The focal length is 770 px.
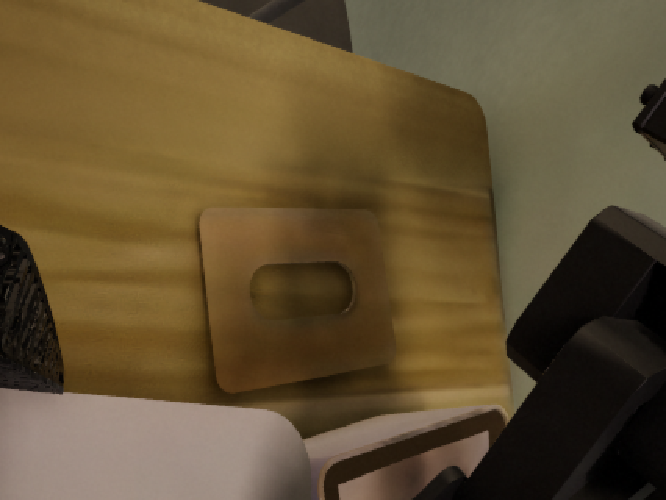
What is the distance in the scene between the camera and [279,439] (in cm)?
25.3

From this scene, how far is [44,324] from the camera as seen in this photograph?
0.566 ft

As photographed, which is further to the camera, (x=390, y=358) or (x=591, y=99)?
(x=591, y=99)

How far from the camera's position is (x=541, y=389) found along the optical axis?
16.7 cm

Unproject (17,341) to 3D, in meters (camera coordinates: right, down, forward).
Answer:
(-0.064, 0.019, 0.157)

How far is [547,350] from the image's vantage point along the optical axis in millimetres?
179

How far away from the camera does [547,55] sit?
22.99 inches

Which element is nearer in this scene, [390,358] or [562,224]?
[390,358]

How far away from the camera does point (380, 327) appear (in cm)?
47.2

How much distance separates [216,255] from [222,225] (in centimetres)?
1.7

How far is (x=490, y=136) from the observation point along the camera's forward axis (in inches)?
24.17

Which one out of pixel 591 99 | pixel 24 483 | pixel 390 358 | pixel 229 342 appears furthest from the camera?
pixel 591 99

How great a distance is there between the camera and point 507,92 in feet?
1.997

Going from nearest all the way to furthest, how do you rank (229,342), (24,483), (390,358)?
1. (24,483)
2. (229,342)
3. (390,358)

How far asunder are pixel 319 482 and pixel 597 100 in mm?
359

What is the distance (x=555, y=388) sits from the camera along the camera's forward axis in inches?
6.50

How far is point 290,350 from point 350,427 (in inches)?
2.19

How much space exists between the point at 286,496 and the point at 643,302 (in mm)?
132

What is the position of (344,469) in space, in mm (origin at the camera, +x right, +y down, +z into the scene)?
(7, 123, 433)

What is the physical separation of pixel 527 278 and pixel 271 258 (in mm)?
225

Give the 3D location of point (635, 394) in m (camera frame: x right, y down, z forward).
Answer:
(0.060, 0.029, 0.155)

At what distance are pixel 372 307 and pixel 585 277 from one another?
0.973ft
